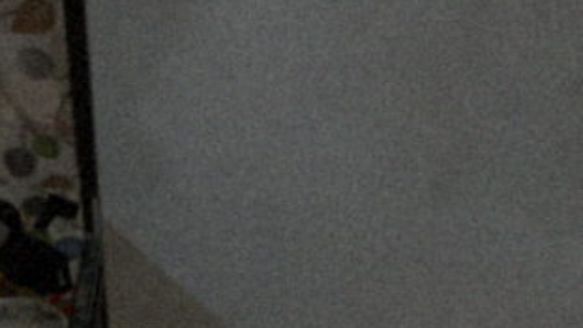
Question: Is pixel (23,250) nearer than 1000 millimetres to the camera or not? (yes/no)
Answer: yes

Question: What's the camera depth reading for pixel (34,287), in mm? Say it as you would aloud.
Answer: seven hundred ninety-seven millimetres

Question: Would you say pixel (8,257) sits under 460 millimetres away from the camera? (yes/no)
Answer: no

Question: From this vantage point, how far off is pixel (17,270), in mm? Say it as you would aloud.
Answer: seven hundred ninety millimetres

